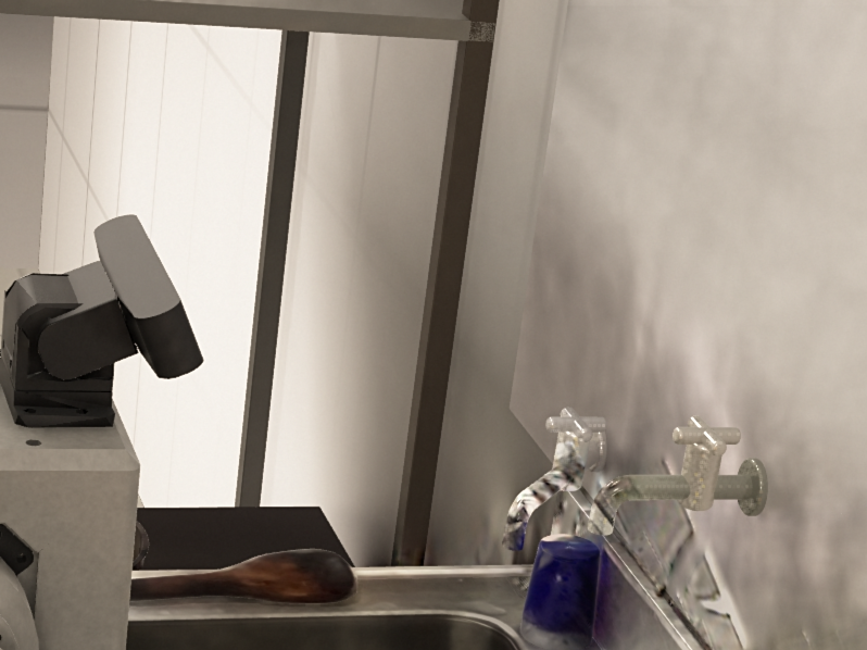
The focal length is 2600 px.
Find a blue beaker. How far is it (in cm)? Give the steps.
Location: (556, 563)
Edge pixels: (528, 589), (596, 596)
Span in pixels = sqrt((596 - 528)**2 + (596 - 589)**2) = 68 px
Actual span ~ 7.2 cm
Depth = focal length * actual span / span in pixels = 2600 * 7.2 / 68 = 275.3 cm
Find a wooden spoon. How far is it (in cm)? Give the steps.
Location: (304, 584)
Edge pixels: (157, 576), (357, 576)
Span in pixels = 357 - 157 = 200 px
Actual span ~ 21.5 cm
Depth = focal length * actual span / span in pixels = 2600 * 21.5 / 200 = 279.5 cm
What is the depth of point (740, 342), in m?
2.45
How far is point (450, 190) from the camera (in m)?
3.15
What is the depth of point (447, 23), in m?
3.06
